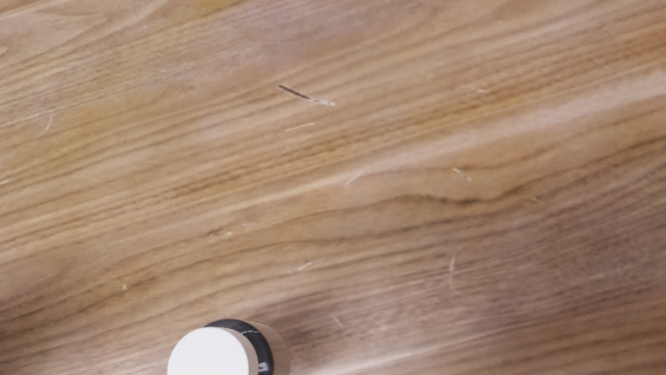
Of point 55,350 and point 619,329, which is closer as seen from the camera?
point 619,329

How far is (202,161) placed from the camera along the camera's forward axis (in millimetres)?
385

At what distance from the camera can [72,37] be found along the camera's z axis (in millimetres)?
417

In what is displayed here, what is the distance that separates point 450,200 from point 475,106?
0.198ft

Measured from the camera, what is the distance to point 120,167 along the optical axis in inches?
15.37

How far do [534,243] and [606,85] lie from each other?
0.10 metres

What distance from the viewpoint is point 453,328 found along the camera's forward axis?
34.5cm

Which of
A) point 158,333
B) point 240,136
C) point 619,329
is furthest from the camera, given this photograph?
point 240,136

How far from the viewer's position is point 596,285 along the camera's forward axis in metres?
0.34

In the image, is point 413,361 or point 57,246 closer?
point 413,361

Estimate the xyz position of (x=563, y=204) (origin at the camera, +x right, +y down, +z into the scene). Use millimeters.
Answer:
(131, 10, 354)

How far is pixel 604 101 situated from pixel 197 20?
0.26m

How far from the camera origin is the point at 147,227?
1.243 ft

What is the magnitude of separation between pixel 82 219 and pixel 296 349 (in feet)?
0.51

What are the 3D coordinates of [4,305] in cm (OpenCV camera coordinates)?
(-19.9, 7.2, 37.7)

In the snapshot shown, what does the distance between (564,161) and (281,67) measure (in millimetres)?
180

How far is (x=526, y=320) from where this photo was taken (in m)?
0.34

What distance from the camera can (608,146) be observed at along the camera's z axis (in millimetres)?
359

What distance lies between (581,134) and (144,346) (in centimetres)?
28.2

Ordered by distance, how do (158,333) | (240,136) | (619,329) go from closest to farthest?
1. (619,329)
2. (158,333)
3. (240,136)

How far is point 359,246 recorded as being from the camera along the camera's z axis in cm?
36.1

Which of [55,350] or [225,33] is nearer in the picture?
[55,350]

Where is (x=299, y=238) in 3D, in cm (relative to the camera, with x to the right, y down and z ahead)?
(-2.0, 3.0, 36.7)
